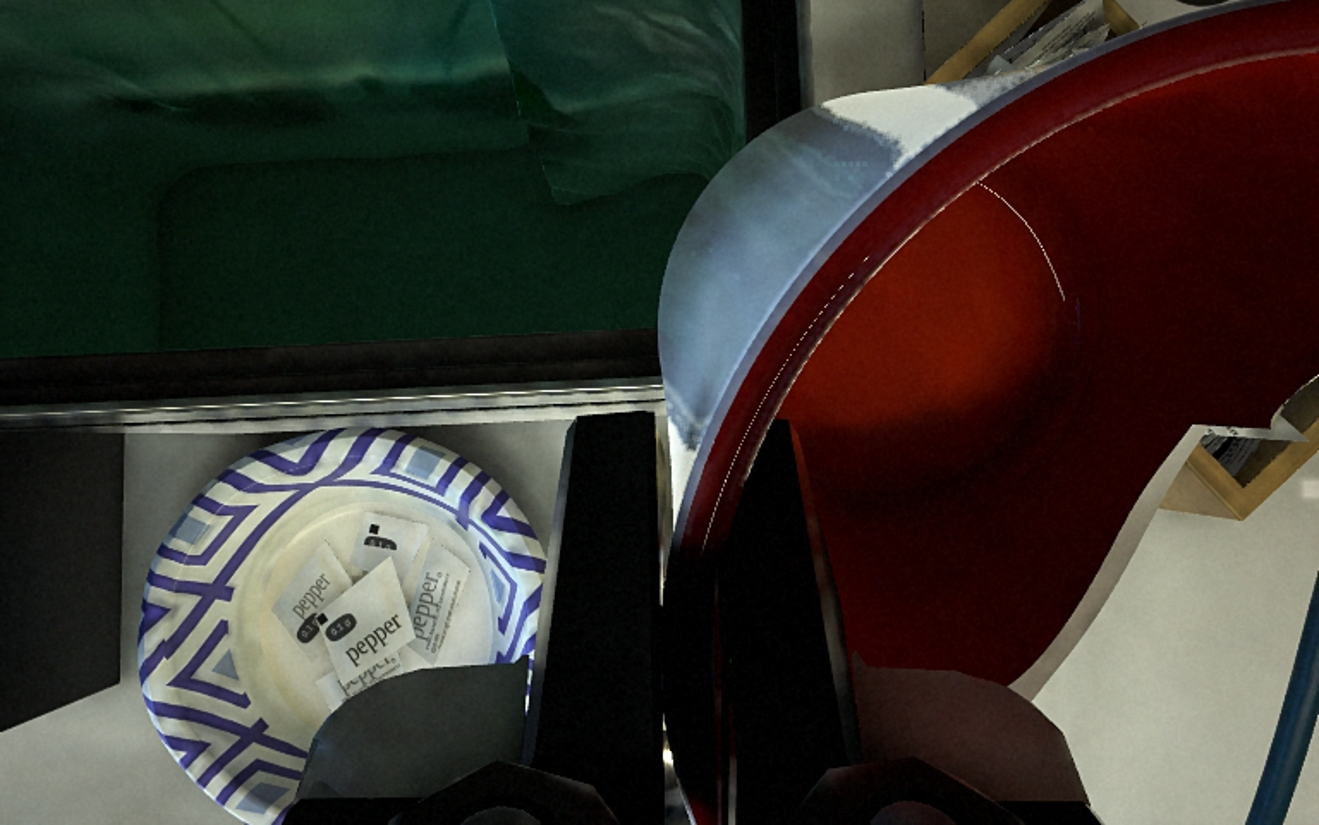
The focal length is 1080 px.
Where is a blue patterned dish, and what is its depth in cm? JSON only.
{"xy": [308, 487], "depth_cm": 40.5}
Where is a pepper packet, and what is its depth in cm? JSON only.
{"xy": [354, 629], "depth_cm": 41.7}
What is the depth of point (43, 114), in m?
0.34
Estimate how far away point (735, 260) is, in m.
0.11
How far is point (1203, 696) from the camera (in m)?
0.41
